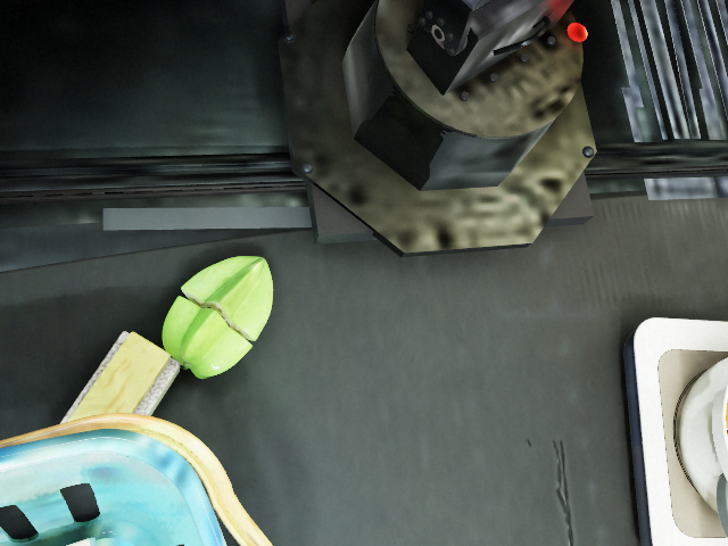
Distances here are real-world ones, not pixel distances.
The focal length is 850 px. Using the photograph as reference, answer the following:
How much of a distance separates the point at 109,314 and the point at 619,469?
32.9cm

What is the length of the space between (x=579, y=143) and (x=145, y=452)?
351 mm

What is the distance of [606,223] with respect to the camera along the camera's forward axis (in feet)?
1.922

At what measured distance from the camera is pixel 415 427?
514mm

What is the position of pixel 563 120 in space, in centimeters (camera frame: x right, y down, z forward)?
(13.3, -10.2, 56.1)

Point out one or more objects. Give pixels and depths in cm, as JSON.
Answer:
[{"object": "green toy food", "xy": [197, 346], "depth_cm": 45.9}, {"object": "yellow toy food block", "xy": [123, 367], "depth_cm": 45.5}]

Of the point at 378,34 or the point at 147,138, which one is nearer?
the point at 378,34

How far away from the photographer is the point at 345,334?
52.2 cm

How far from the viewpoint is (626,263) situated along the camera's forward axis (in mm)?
580

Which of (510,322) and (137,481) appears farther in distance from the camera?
(510,322)

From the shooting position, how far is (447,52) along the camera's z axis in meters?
0.432

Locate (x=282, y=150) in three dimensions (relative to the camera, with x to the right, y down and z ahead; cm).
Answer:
(-5.3, -8.0, 55.1)

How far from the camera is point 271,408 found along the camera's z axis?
499mm

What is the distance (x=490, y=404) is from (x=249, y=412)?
150 mm

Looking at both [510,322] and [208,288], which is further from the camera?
[510,322]

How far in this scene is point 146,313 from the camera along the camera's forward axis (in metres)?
0.500

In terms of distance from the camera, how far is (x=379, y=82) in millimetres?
469

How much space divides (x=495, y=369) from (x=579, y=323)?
0.227ft
